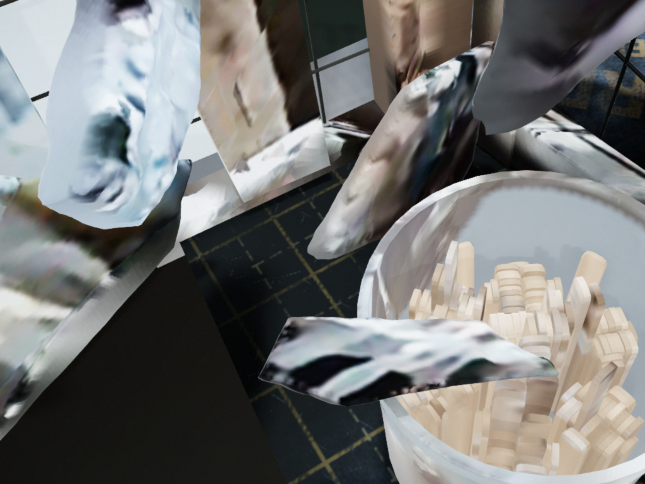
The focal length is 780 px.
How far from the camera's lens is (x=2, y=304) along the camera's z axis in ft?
1.290

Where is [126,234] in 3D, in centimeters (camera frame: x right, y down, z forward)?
(-10.0, -0.4, 39.5)

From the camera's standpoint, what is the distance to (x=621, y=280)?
340 mm

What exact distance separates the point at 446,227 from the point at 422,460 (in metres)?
0.101

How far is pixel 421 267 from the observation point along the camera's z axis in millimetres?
348

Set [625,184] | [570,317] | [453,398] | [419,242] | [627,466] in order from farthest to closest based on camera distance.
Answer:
[625,184] > [419,242] > [453,398] > [570,317] > [627,466]

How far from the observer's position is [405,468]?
1.091 ft

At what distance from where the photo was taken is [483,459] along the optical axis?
0.307 m

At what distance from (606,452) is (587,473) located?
5.9 centimetres

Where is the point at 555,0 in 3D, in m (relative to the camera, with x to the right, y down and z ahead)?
(0.028, -0.029, 0.093)

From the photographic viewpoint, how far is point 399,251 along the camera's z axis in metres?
0.323

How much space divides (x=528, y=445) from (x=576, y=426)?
24mm

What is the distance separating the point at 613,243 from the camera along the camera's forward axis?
0.329 m

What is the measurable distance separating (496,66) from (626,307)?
0.276m

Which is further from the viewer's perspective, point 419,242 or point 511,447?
point 419,242

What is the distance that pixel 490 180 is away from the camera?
12.72 inches

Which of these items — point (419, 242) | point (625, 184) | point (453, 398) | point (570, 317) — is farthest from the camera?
point (625, 184)

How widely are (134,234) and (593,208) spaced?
22.3 centimetres

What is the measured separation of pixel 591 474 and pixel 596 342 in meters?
0.092

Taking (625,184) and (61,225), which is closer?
(61,225)

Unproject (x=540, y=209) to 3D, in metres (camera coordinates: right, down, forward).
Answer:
(0.095, -0.014, 0.336)

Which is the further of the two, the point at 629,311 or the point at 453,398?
the point at 629,311

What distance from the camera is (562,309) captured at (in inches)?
11.50
